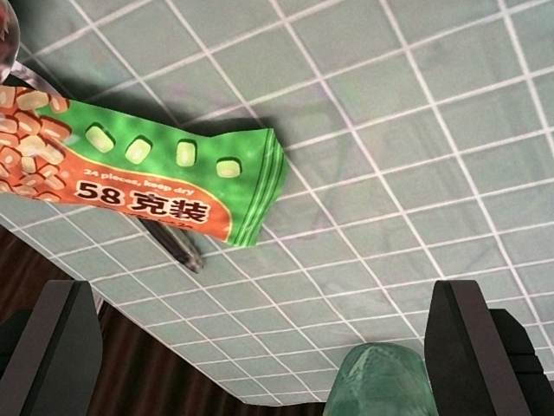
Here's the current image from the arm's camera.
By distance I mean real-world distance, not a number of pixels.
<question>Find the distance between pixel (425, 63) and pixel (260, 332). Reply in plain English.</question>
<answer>The direct distance between pixel (425, 63) and pixel (260, 332) works out to 32.0cm.</answer>
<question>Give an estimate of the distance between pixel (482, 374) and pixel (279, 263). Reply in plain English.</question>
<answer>In the real scene, pixel (482, 374) and pixel (279, 263) are separated by 38.0cm, point to point.</answer>
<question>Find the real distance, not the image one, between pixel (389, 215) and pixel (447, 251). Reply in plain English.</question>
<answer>The real-world distance between pixel (389, 215) and pixel (447, 251) is approximately 5.4cm.</answer>
